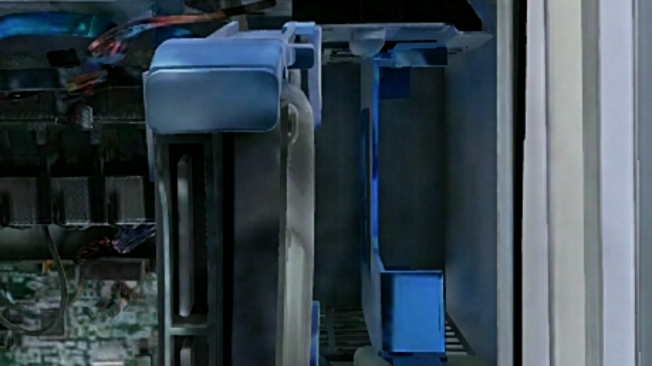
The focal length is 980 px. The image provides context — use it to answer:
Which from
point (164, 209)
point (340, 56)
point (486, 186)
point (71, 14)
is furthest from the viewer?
point (340, 56)

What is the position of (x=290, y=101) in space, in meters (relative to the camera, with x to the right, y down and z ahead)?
(-0.005, -0.012, 0.146)

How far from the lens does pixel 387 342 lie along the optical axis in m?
0.31

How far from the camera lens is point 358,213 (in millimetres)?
449

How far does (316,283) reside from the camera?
451mm

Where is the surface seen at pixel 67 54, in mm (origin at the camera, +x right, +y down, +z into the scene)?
(-87, -43, 326)

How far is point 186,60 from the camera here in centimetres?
11.8

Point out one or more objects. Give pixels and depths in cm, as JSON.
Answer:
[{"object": "hard drive", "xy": [257, 329], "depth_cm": 12.8}]

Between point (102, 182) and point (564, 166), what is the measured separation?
218 mm

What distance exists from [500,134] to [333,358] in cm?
11.2

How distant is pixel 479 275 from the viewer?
1.152 feet

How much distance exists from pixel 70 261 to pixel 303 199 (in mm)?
325

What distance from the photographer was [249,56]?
0.389 ft

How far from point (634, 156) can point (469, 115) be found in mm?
132

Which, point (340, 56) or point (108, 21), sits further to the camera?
point (340, 56)

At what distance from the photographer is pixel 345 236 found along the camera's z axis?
44.9 centimetres

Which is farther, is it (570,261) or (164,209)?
(570,261)

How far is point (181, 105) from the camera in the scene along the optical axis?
11.3cm
